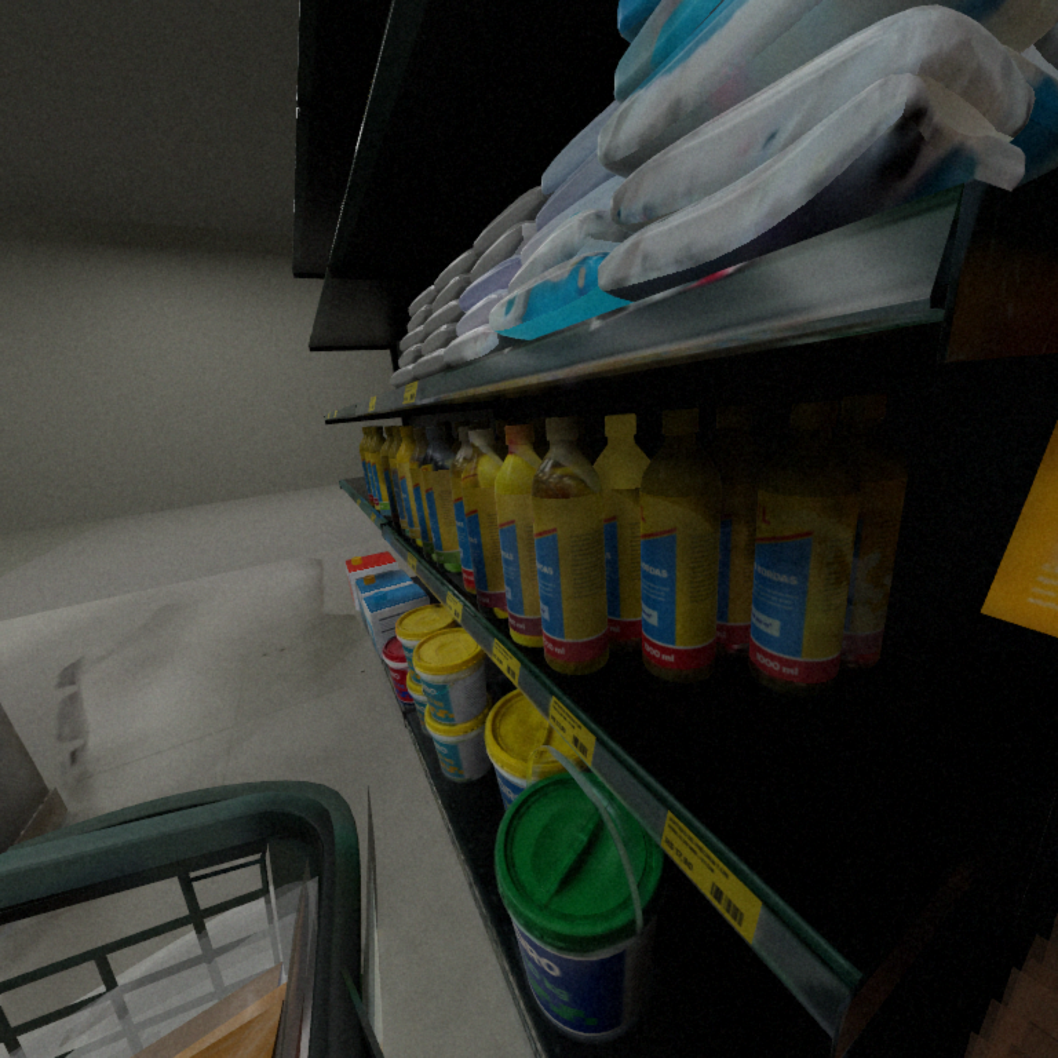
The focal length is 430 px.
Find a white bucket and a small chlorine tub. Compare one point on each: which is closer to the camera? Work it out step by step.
White bucket: at (590, 898), depth ≈ 63.4 cm
Small chlorine tub: at (462, 661), depth ≈ 106.4 cm
Comparison: 63.4 < 106.4
Closer to the camera: white bucket
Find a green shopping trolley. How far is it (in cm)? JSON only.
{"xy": [328, 843], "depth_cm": 23.9}
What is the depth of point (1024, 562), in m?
0.16
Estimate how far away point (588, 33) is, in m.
0.48
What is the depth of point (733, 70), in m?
0.18
